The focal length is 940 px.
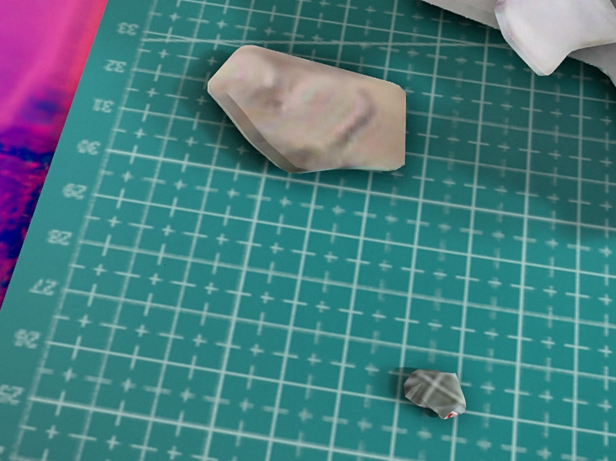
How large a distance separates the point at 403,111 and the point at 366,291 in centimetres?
3.5

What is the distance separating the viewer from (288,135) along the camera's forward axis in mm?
172

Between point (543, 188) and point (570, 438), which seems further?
point (543, 188)

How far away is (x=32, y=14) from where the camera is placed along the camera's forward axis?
205 millimetres

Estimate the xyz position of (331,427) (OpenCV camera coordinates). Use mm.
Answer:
(4, 33, 156)

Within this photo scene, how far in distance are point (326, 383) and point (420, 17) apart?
84 mm

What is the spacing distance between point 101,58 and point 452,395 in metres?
0.097

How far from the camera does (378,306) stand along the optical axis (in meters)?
0.167

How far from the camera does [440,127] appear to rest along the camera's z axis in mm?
185

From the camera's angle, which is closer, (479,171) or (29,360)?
(29,360)

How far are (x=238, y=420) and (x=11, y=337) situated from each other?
0.041 metres

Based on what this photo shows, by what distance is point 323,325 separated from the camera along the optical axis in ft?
0.540

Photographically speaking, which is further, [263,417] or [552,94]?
[552,94]

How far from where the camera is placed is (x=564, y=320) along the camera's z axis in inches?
6.54

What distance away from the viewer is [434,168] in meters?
0.181

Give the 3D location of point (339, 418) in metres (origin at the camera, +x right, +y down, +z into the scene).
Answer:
(0.005, 0.031, 0.157)

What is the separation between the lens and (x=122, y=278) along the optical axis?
16.7 centimetres

